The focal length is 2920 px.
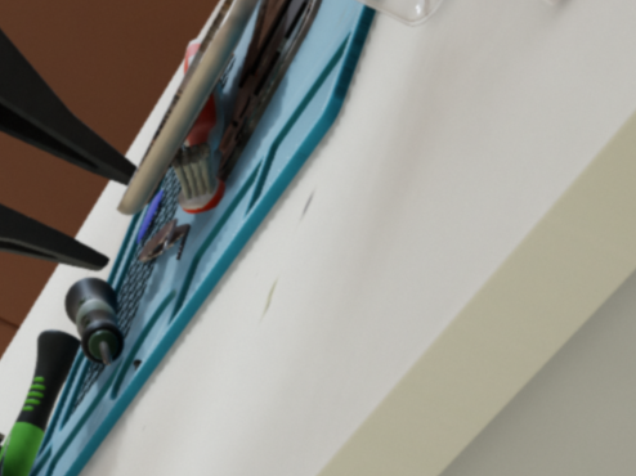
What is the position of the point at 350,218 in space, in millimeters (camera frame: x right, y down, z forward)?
(7, -4, 631)

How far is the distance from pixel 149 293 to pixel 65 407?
0.107 m

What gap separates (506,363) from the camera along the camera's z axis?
19.43 inches

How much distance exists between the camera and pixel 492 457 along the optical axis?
54.4 cm

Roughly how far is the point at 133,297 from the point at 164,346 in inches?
5.53

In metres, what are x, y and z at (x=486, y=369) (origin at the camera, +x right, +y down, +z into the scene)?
(0.029, 0.022, 0.497)

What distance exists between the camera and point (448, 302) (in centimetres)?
49.6

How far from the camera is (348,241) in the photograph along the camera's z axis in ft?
2.036

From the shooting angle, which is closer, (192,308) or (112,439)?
(192,308)

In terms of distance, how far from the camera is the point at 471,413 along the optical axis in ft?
1.669

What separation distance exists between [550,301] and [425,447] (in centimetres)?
5.6

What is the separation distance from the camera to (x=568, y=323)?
18.88 inches

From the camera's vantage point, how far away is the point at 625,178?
445 millimetres

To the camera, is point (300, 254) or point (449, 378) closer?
point (449, 378)

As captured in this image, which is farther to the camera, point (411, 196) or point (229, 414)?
point (229, 414)

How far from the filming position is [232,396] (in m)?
0.676

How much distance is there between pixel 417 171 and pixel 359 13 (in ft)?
0.513
